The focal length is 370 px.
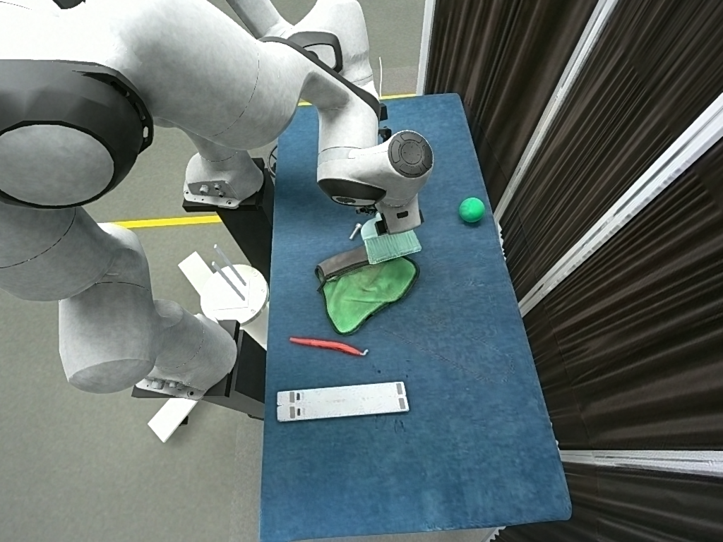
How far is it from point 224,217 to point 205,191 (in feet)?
0.425

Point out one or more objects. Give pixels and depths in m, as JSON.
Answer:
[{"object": "long white slab", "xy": [326, 405], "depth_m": 0.773}]

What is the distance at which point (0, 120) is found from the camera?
21.0 cm

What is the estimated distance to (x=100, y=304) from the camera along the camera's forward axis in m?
0.468

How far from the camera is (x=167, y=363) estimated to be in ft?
2.113

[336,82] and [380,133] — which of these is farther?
[380,133]

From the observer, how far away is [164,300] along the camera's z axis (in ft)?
2.106

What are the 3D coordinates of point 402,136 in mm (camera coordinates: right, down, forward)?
(58, -192, 522)

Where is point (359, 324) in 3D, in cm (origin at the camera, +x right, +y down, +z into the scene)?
(-0.4, 12.5, 85.5)

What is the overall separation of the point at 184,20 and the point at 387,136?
1.849 ft

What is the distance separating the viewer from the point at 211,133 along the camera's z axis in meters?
0.354

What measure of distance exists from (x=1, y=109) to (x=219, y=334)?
631 millimetres

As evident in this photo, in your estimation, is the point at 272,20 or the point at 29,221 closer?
the point at 29,221

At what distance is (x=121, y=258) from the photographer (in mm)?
482

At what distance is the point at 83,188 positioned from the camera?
25.8 centimetres

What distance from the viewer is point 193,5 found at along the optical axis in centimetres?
28.6

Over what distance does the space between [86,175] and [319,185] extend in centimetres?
35.9

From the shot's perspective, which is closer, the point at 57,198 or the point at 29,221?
the point at 57,198
